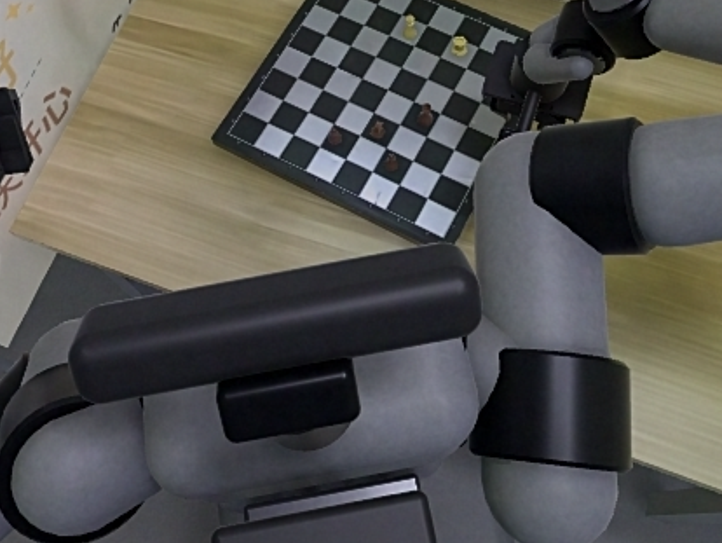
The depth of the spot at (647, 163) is 492 mm.
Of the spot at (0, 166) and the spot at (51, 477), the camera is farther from the spot at (0, 166).
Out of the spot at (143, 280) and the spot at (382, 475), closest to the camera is the spot at (382, 475).
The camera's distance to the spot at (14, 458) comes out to 507 mm.
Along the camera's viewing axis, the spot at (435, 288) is 354 mm out.
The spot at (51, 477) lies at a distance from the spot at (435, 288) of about 275 mm.
